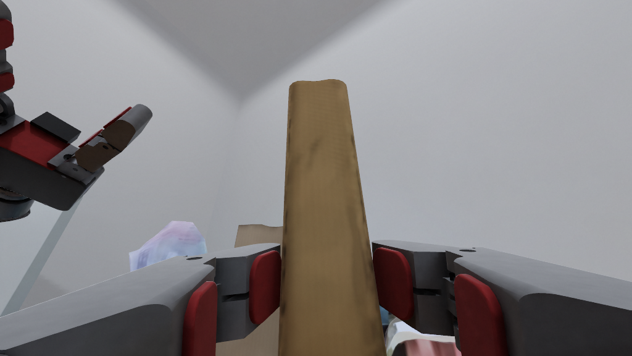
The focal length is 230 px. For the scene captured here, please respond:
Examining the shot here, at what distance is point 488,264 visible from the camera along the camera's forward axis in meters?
0.070

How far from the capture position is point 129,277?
0.217 ft

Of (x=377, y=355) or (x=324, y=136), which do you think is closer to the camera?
(x=377, y=355)

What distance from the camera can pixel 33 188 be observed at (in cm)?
32.9

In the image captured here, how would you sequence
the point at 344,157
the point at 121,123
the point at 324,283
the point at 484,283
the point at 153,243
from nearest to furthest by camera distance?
1. the point at 484,283
2. the point at 324,283
3. the point at 344,157
4. the point at 121,123
5. the point at 153,243

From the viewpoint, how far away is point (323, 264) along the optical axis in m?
0.121

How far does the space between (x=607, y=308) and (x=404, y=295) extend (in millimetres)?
73

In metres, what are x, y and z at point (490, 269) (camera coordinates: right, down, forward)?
(0.049, 0.026, 0.064)

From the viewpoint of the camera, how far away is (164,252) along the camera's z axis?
1.773 ft

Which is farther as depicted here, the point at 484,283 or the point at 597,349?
the point at 484,283

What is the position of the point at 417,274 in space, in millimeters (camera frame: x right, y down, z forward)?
(45, 43, 102)

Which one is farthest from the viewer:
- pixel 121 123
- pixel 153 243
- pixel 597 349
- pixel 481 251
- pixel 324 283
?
pixel 153 243

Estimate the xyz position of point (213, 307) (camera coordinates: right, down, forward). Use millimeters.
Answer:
(-32, 40, 70)

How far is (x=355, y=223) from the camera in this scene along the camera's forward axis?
13.1 cm

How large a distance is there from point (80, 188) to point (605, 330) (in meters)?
0.477

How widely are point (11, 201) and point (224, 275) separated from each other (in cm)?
50.2

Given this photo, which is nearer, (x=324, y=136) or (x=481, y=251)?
(x=481, y=251)

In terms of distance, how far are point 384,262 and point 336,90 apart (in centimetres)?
13.1

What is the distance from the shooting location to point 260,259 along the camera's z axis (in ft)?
0.362

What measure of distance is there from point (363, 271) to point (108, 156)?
328 mm

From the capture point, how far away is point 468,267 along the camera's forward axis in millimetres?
71

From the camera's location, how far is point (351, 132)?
0.165m
